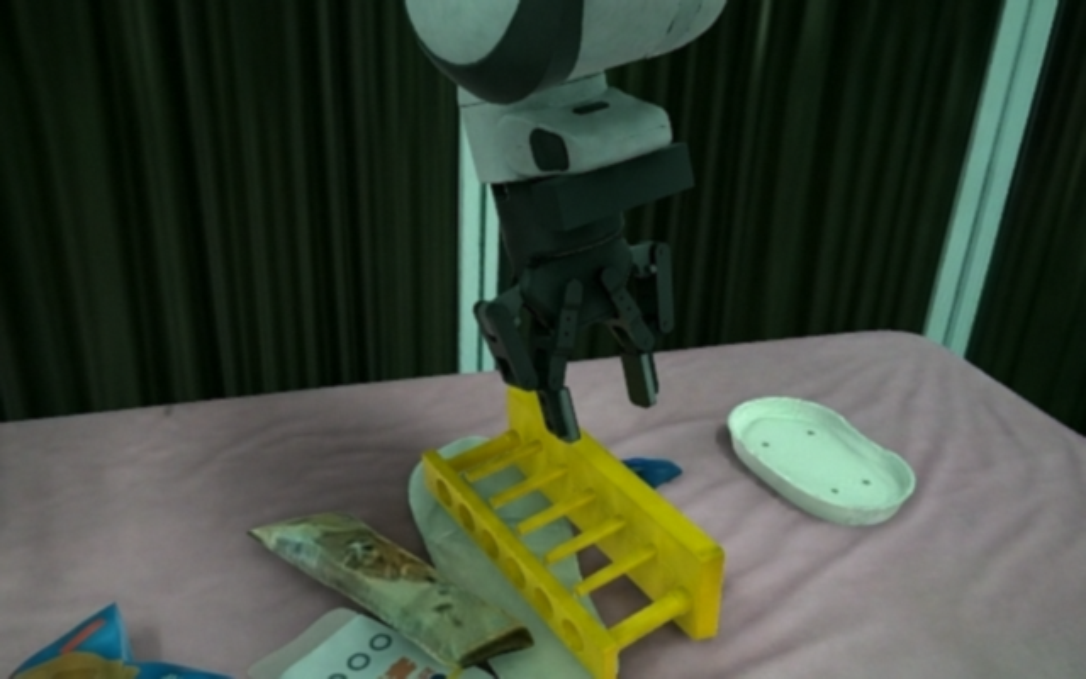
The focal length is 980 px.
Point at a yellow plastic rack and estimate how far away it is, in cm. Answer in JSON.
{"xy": [630, 503], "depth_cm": 62.9}
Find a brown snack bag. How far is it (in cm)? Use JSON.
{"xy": [343, 544], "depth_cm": 65.1}
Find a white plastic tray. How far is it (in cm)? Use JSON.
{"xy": [820, 462], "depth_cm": 80.1}
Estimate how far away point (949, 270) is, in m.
1.237
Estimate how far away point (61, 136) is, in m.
0.950
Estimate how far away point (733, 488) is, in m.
0.777
